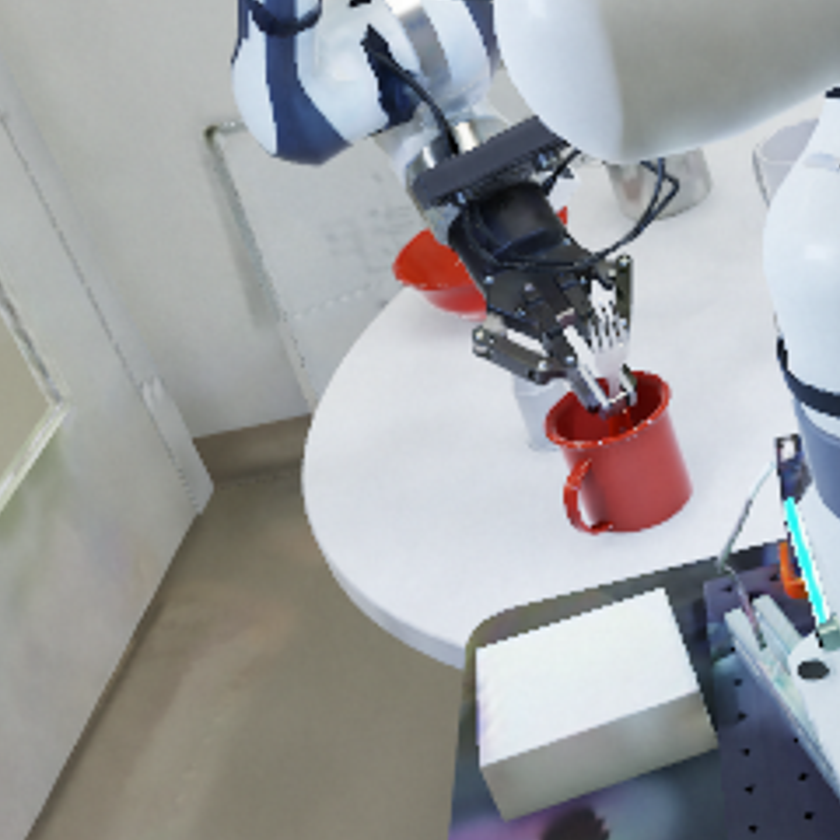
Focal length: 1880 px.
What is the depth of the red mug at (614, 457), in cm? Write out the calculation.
True size ≈ 7.9 cm
Edge pixels: (567, 470), (678, 441)
Size in pixels = √((678 − 567)² + (470 − 441)²) = 115 px
Distance from the camera = focal length × true size ÷ size in pixels = 1880 × 7.9 ÷ 115 = 129.1 cm
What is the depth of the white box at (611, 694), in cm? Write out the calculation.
True size ≈ 10.9 cm
Edge pixels: (479, 739), (692, 668)
Size in pixels = √((692 − 479)² + (739 − 668)²) = 225 px
Distance from the camera = focal length × true size ÷ size in pixels = 1880 × 10.9 ÷ 225 = 91.1 cm
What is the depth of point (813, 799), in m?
0.848
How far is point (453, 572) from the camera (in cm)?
132.9
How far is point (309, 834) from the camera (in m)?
2.301
